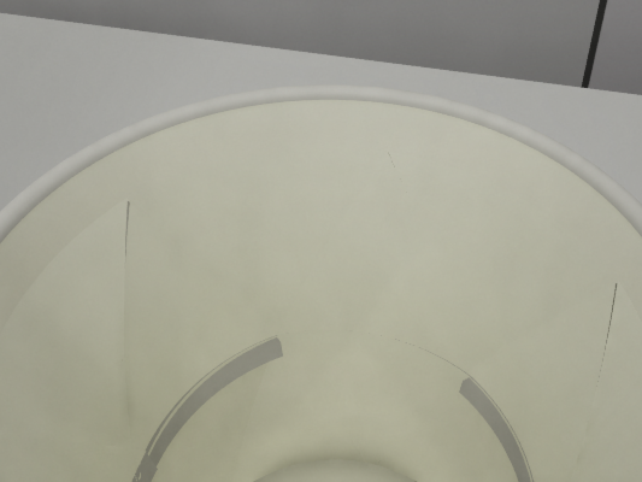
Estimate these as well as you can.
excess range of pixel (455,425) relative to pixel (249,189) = 21 millimeters
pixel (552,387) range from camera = 98 millimeters
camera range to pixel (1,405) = 79 millimeters
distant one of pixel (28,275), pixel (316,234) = Pixel (316,234)
